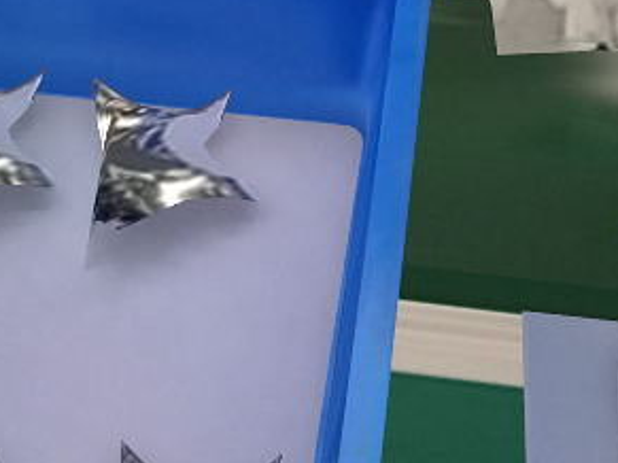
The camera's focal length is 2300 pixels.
Operator: Checking: how far is the spot at 372,317 from my camera right now? (in centimeters)
Robot: 72.6
Operator: Give me the depth of the off-white scrap at pixel 553,3. (in centimeters)
Robot: 126.0
Operator: What is the distance between the camera and the spot at 221,321? (in centimeters)
Robot: 83.4
Operator: ok so the spot at 357,294 and the spot at 249,107, which one is further away from the camera in this shot
Robot: spot at 249,107
